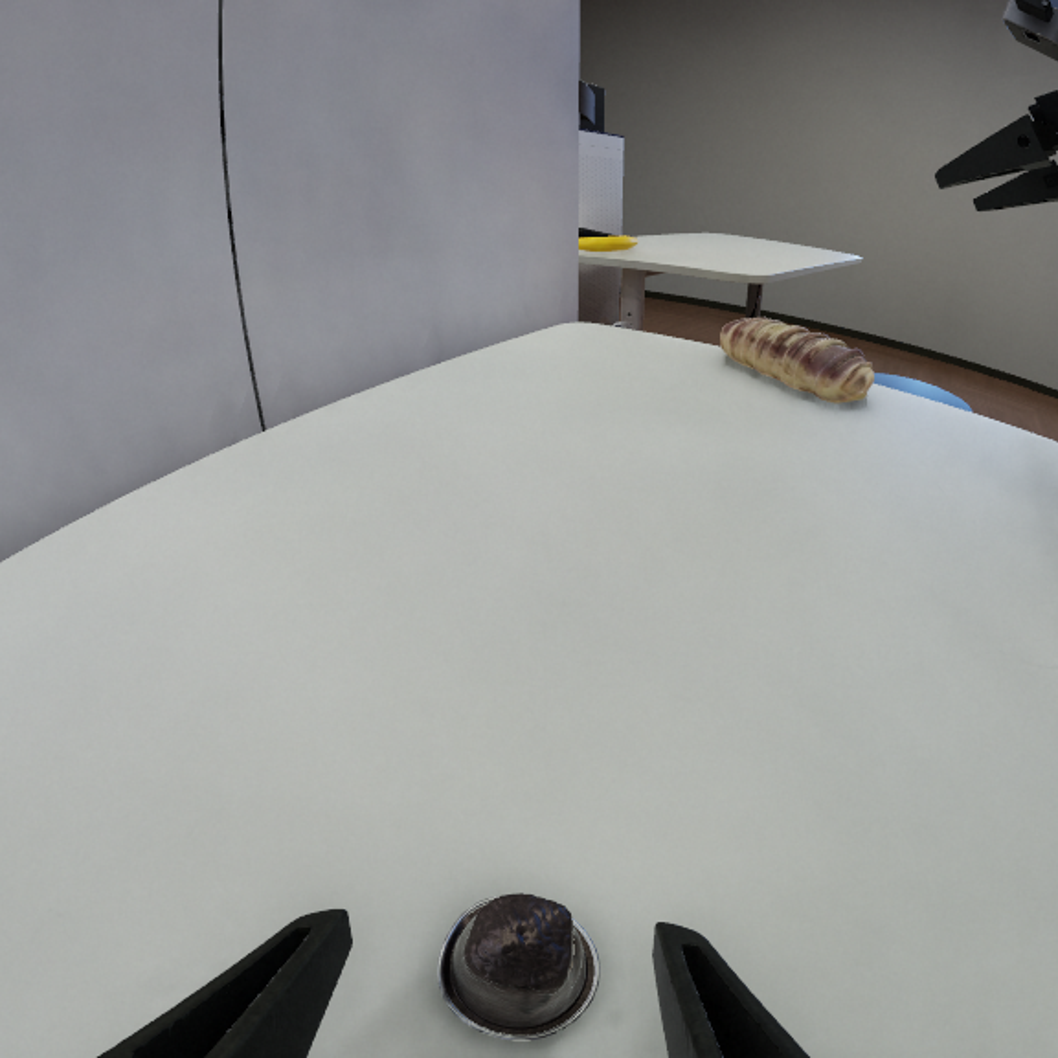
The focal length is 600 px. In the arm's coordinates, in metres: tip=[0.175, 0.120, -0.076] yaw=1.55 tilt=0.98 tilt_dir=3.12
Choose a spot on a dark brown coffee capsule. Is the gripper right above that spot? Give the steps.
Dark brown coffee capsule: at (500, 943)
Where the gripper would land: (501, 962)
Error right in the picture ≈ 0.000 m
Error up in the picture ≈ 0.004 m
Picture right, in the arm's axes = (cos(yaw), sin(yaw)) = (cos(1.55), sin(1.55)) = (0.021, 1.000)
Picture up, in the arm's axes = (-sin(yaw), cos(yaw)) = (-1.000, 0.021)
Move = error right × picture right + error up × picture up = 0.000 × (0.021, 1.000) + 0.004 × (-1.000, 0.021) = (-0.004, 0.000) m
New position = tip + move = (0.175, 0.120) + (-0.004, 0.000) = (0.171, 0.120) m
Length of the move = √((-0.004)² + 0.000²) = 0.004 m
Lined up (within 0.02 m)? 0.004 < 0.02, so yes
